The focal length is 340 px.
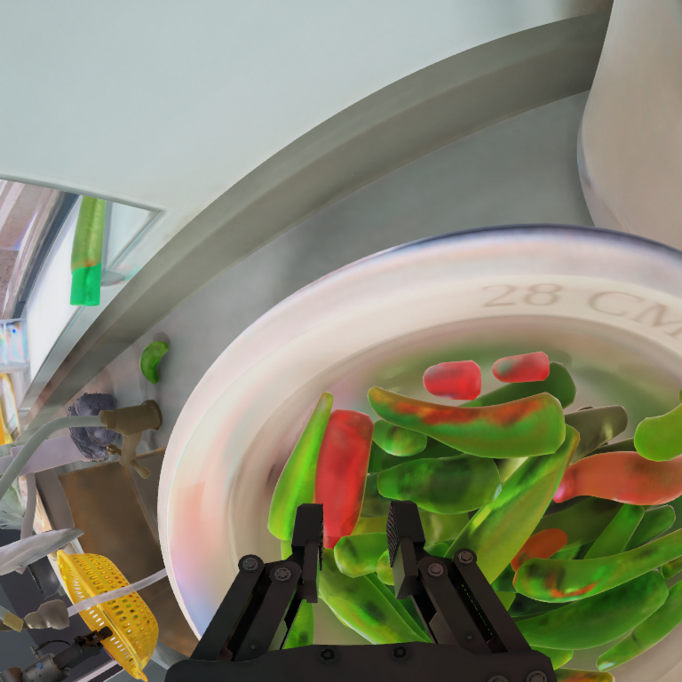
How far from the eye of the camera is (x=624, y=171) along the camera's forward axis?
76 mm

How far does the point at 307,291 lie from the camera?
0.08 m

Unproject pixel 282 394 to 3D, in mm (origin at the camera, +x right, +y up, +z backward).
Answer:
(-20, -19, -116)

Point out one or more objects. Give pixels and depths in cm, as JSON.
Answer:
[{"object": "yellow plastic basket", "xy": [146, 640], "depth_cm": 28.6}, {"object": "green tube", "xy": [95, 223], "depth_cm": 17.2}, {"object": "brown branched fitting", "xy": [123, 420], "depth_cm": 24.4}, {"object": "glossy green pepper", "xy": [352, 618], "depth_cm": 11.1}]

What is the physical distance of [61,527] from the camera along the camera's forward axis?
422 mm

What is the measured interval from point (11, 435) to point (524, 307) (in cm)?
68.2

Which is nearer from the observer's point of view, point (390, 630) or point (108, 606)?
point (390, 630)

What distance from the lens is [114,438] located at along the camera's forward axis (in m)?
0.31

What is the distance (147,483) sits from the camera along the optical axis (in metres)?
0.65

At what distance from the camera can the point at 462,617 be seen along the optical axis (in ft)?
0.20

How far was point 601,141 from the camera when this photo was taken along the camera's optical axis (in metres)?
0.09

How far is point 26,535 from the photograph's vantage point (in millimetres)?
234

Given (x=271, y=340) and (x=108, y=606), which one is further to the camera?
(x=108, y=606)

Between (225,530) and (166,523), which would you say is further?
(225,530)

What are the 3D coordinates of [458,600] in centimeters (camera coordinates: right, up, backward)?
(3.1, -6.9, -6.7)

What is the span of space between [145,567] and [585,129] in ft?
3.30

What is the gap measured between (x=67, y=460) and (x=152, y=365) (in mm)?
267

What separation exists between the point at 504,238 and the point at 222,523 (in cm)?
16.0
